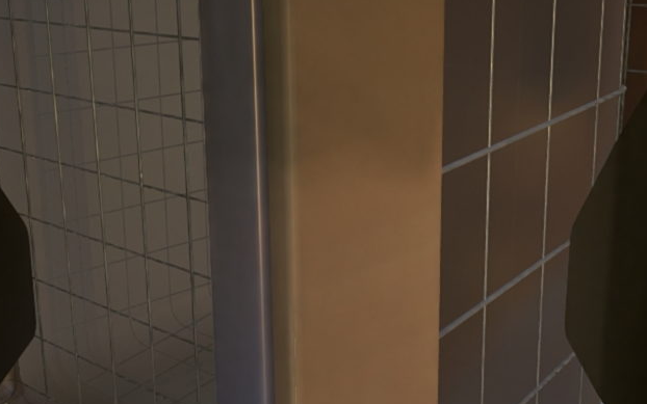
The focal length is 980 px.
Operator: If I'm looking through this camera, how far away is the point at (630, 361)? Tell me briefly.
Robot: 0.080 m or so.
Operator: depth of the point at (328, 212)
Tell me briefly.
Robot: I'd say 0.133 m.
Operator: How far back from the point at (437, 261) is the point at (81, 297) along the optical axis? Tell me briefly.
Robot: The gap is 0.349 m.
Operator: need distance the point at (327, 278) to the point at (81, 297)
Tell me briefly.
Robot: Straight line: 0.390 m.
Operator: Is the point at (385, 275) farther from the camera than the point at (108, 370)?
Robot: no
Operator: How far back from the lens is the point at (327, 278)? Tell me briefly.
Robot: Roughly 0.135 m.
Operator: what's the real distance the point at (108, 370) to the point at (437, 261)
Tell me briefly.
Robot: I'd say 0.376 m.
